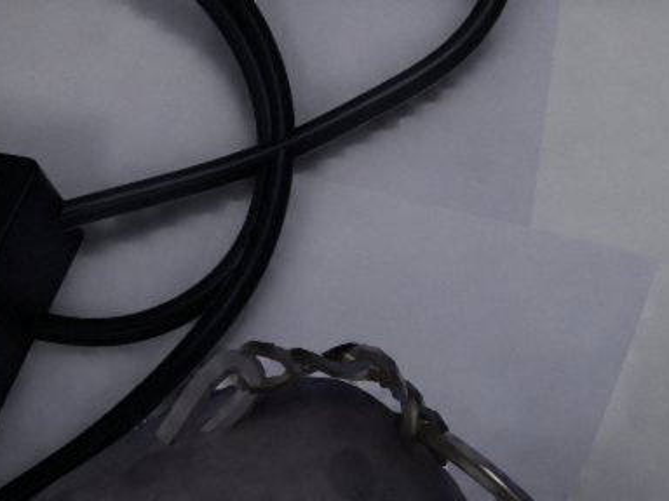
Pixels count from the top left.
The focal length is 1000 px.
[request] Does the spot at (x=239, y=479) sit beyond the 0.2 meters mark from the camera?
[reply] Nope
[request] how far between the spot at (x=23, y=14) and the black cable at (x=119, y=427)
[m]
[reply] About 0.128 meters
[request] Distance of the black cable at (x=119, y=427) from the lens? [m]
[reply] About 0.216 meters
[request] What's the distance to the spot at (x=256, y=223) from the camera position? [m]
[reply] About 0.231 meters
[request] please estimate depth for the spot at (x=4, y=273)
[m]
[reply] About 0.214 meters
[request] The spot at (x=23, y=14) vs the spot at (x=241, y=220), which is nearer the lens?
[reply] The spot at (x=241, y=220)
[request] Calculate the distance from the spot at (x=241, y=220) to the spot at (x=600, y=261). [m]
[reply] About 0.085 meters
